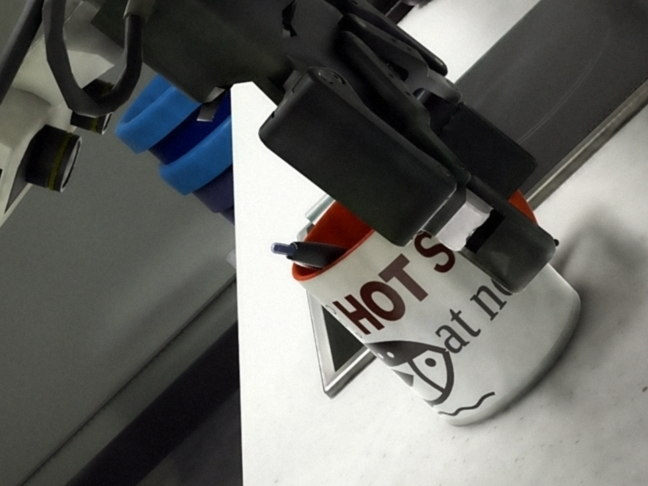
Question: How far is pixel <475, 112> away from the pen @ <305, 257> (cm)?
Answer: About 9.3 centimeters, straight-line.

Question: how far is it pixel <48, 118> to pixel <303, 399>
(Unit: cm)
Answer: About 35.3 centimeters.

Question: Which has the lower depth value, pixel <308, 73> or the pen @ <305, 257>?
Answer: Pixel <308, 73> sits closer.

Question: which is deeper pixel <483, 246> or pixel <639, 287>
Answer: The more distant is pixel <639, 287>.

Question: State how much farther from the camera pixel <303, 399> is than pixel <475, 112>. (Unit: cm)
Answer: Roughly 25.9 centimeters.

